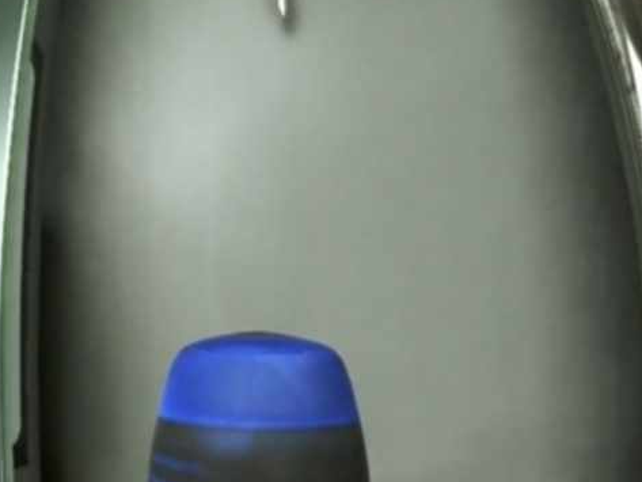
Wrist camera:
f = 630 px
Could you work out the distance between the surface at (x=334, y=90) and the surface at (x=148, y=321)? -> 4.9 in.
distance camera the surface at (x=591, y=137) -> 11.0 in.
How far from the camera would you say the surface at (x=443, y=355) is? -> 9.5 in.
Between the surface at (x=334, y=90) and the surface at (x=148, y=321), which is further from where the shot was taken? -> The surface at (x=334, y=90).
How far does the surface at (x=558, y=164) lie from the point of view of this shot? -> 10.7 in.
